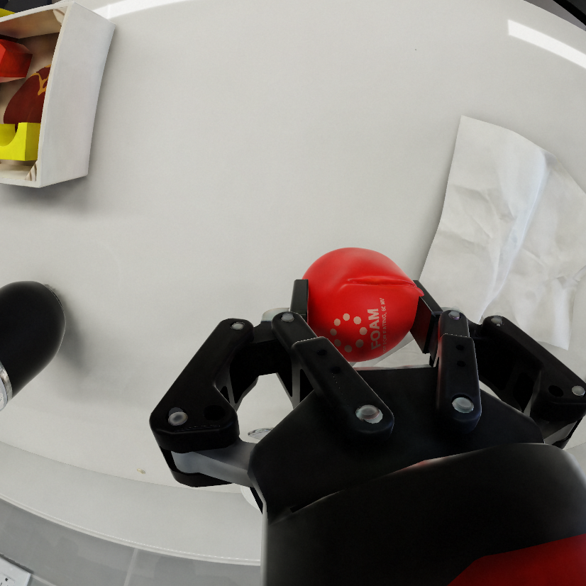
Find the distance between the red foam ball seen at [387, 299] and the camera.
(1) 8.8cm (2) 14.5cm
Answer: 2
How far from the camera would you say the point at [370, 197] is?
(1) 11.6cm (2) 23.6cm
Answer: 2
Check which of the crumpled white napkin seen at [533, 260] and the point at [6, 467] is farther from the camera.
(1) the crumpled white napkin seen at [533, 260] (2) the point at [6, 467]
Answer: 2
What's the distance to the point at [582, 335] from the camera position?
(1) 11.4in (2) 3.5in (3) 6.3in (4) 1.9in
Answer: 1
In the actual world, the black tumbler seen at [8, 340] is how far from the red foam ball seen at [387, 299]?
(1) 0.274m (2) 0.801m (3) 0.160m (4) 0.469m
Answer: 1
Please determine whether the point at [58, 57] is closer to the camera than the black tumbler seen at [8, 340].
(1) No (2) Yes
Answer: 2
